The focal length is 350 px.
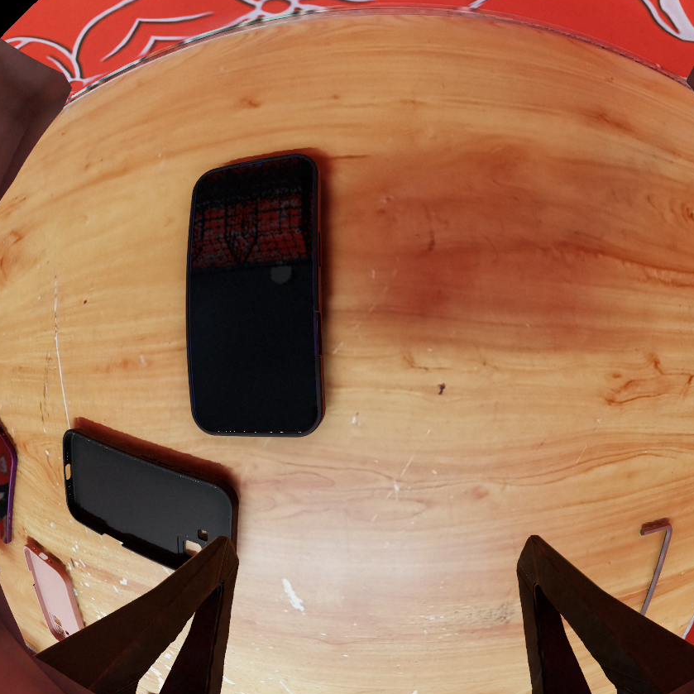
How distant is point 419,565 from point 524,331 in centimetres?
14.6

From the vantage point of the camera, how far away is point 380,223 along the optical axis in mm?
174

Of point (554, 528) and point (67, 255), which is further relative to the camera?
point (67, 255)

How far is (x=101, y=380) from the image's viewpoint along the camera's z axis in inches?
7.69

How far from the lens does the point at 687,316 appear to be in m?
0.15

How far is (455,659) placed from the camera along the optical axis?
0.17 m

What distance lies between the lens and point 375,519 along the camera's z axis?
0.17 m

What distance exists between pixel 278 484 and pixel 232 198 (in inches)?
6.29

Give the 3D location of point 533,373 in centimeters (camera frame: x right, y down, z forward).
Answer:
(9.8, 1.3, 16.5)

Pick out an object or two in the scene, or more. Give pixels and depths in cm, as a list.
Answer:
- hex key (667, 526): 14.3 cm
- black rounded slab (315, 214): 16.5 cm
- pink phone case (56, 598): 20.6 cm

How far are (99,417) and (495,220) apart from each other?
0.28 meters

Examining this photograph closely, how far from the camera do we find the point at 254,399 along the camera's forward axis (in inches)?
6.71

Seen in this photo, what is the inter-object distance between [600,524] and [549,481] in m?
0.06

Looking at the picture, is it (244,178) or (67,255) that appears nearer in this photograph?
(244,178)

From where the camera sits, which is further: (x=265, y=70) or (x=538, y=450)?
(x=265, y=70)

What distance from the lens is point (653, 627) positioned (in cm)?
3.2

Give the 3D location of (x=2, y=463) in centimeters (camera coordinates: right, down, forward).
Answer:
(-33.9, 10.1, 20.4)

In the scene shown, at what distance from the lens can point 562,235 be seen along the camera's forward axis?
0.16 m
